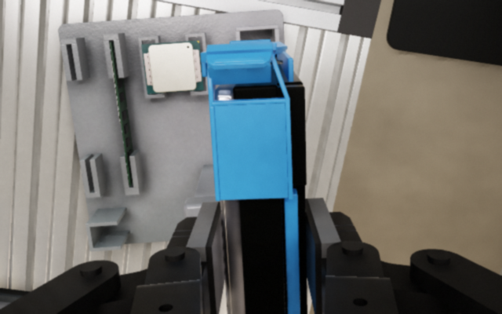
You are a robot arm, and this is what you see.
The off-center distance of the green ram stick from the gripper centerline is 13.1 centimeters to the left.
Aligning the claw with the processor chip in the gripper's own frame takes 7.8 centimeters to the left and 2.8 centimeters up.
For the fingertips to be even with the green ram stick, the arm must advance 29.5 centimeters.
